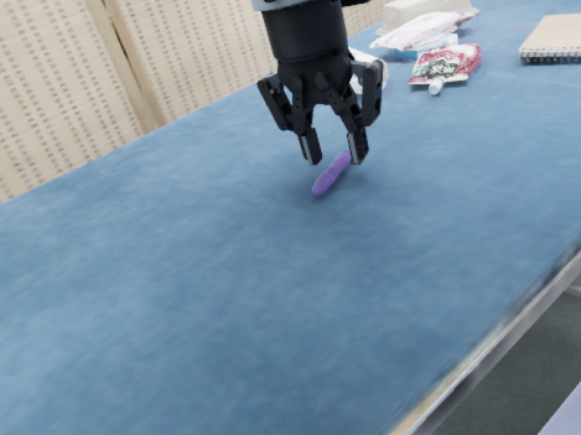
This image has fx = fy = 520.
* **shallower of the brown spiral notebook seen at (546, 42) and the point at (415, 383):** point at (415, 383)
* **the point at (109, 262)/the point at (285, 276) closer to camera:** point at (285, 276)
* **foreground pick, the point at (25, 274) vs the point at (347, 249):** point at (347, 249)
* **dist the point at (347, 249) to the brown spiral notebook seen at (546, 42) (inches):** 19.2
* **farther item, the point at (30, 213) vs the point at (403, 211):** point at (30, 213)
